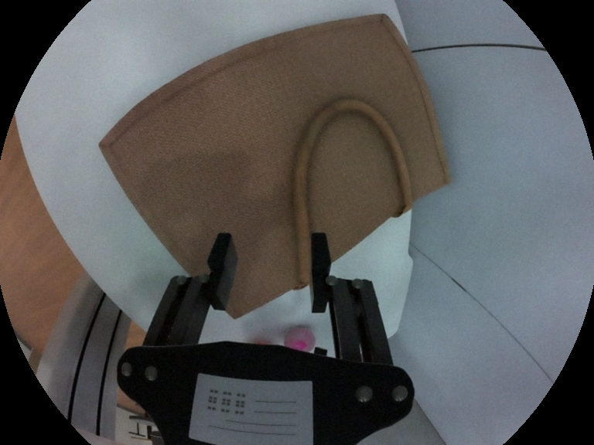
How far into the scene is the spot at (232, 337), counting from the camera? Roughly is fine. Answer in a sentence.
Measured from the camera, the spot at (232, 337) is 37 cm away.
For this photo, is the spot at (275, 312) or the spot at (269, 277) closer to the camera? Answer in a sentence.
Of the spot at (275, 312) and the spot at (269, 277), the camera is closer to the spot at (269, 277).
What depth does the camera see the brown handbag at pixel (371, 127) at? Roughly is fine. Answer in a sentence.
In camera coordinates, the brown handbag at pixel (371, 127) has a depth of 21 cm.
camera to the spot at (309, 214) distance pls
Roughly is fine. Answer in a sentence.
The range from the camera to the spot at (309, 214) is 23 cm.
Compute the depth of the spot at (214, 175) in camera coordinates. Roughly is fine. Answer in a sentence.
In this image, the depth of the spot at (214, 175) is roughly 19 cm.
